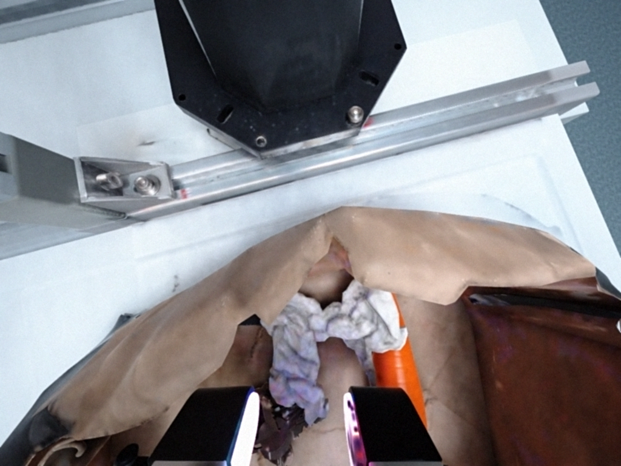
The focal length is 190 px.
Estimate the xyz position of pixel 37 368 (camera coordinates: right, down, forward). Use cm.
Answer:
(-19.4, 9.6, 13.4)

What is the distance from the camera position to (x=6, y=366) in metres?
0.133

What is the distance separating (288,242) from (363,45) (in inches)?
5.37

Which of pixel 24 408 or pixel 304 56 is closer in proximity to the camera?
pixel 304 56

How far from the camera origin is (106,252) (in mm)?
141

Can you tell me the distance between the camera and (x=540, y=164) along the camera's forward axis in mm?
151

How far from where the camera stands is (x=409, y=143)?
0.136 metres

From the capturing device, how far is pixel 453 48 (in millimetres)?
177

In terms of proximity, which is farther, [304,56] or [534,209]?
[534,209]

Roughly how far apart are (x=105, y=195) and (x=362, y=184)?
0.554 feet

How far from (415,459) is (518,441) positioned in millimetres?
113

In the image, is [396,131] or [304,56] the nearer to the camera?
[304,56]

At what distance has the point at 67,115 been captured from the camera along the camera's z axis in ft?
0.554

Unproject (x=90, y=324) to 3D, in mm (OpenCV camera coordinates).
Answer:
(-160, 67, 137)

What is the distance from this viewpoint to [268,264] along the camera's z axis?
0.221ft

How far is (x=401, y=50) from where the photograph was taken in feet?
0.387

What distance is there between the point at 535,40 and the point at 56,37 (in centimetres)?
45.1
